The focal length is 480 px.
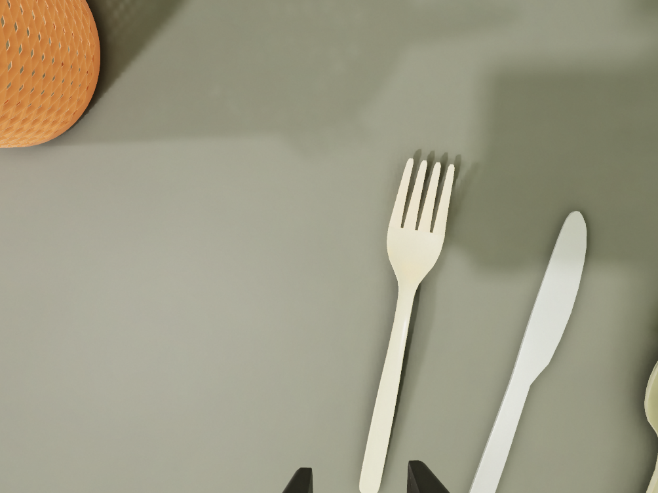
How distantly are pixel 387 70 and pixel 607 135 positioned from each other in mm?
95

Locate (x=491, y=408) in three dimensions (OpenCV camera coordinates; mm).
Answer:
(76, 75, 225)

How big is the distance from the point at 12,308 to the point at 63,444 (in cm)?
7.2

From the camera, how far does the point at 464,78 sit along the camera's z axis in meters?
0.201

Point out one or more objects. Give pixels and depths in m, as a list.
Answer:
- knife [556,300]: 0.212 m
- fork [405,247]: 0.213 m
- orange cup [73,23]: 0.184 m

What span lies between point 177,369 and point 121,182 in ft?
0.297

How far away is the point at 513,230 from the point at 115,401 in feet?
0.665

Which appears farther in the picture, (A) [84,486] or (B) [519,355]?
(A) [84,486]

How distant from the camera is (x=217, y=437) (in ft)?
0.769

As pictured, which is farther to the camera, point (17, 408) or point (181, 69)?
point (17, 408)

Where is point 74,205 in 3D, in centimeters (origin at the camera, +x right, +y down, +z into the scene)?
(-11.5, -1.9, 21.9)

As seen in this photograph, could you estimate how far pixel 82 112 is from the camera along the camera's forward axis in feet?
0.685

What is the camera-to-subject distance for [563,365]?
21.9 centimetres

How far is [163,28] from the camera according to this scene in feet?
0.669

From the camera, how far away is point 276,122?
208 mm

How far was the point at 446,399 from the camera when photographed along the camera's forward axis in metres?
0.225

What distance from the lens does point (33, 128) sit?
19.0 centimetres

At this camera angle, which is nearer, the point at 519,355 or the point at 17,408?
the point at 519,355
